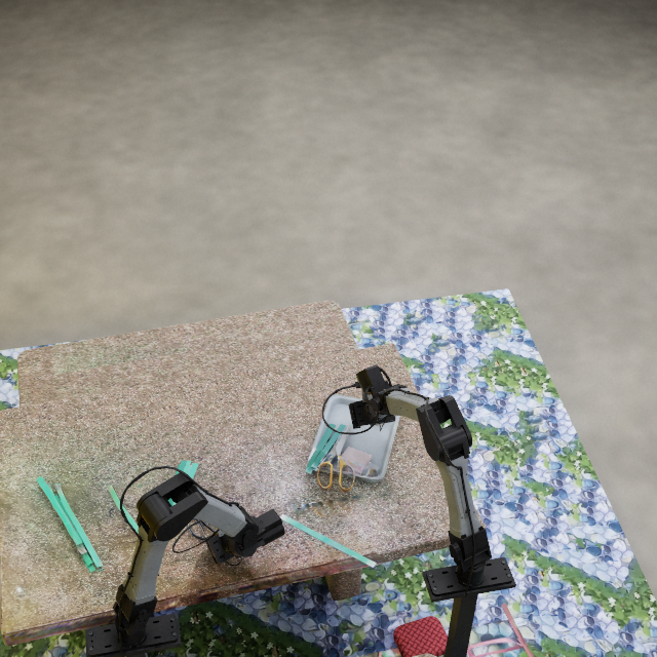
From the viewpoint of this photo, the surface at <149, 512> is 2.03 m away.
Judging by eye, the surface at <165, 617> is 2.27 m from the camera.
Seen from the camera, of the surface at <66, 308> and the surface at <387, 384> the further one is the surface at <66, 308>.
The distance from the camera to the surface at <214, 556> is 2.36 m.
